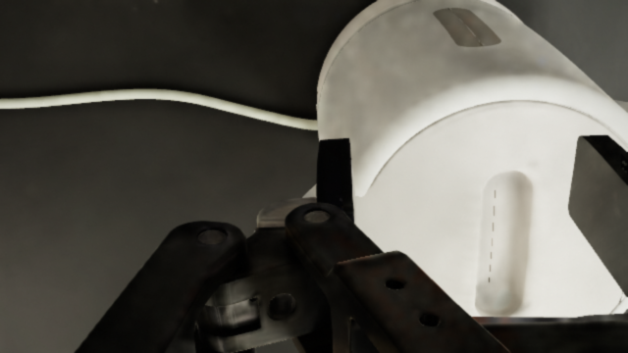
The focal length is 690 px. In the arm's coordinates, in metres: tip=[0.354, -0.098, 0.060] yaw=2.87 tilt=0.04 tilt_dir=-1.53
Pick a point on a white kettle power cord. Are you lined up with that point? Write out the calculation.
White kettle power cord: at (118, 93)
Going straight down, the gripper lands at: (409, 61)
Gap right in the image ≈ -0.158 m
Gap up in the image ≈ -0.044 m
Image right, in the arm's axes = (cos(yaw), sin(yaw)) = (cos(2.87), sin(2.87)) = (-0.963, 0.268)
Image up, in the arm's axes = (-sin(yaw), cos(yaw)) = (-0.268, -0.963)
Move = gap right × image right + gap up × image up = -0.158 × (-0.963, 0.268) + (-0.044) × (-0.268, -0.963) = (0.164, 0.000) m
Goal = tip + move = (0.354, -0.098) + (0.164, 0.000) = (0.518, -0.098) m
Distance to move = √(0.164² + 0.000²) = 0.164 m
Lined up (within 0.02 m)? 0.164 ≥ 0.02, so no
